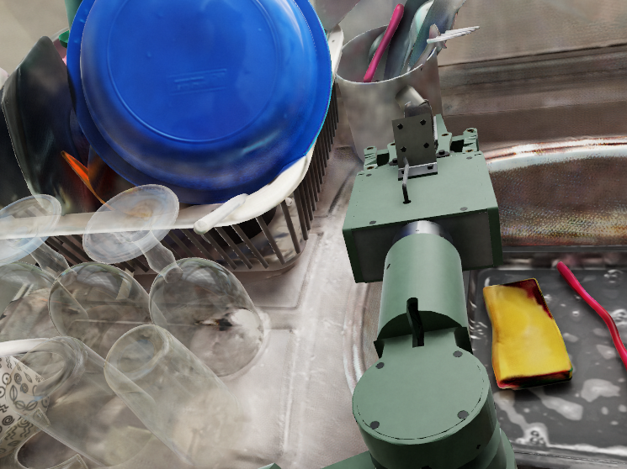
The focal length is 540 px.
Prompt: Identify the one closer to the camera: the clear drinking glass seen at [233, 324] or the slotted spatula seen at [331, 13].
Response: The clear drinking glass

Prompt: Guess how far the point at [395, 311] is from the lens.
Response: Around 24.3 centimeters

Prompt: Depth to the blue plastic bowl seen at [151, 46], please.
Response: Around 41.3 centimeters

Prompt: Depth of the clear glass mug seen at [51, 372] from the viewer?
Response: Around 39.8 centimeters

Prompt: Give me the range from the camera to the point at [240, 118].
Response: Around 41.5 centimeters

Prompt: ok so the point at [347, 302] and the point at [472, 99], which one is further away from the camera in this shot
Response: The point at [472, 99]

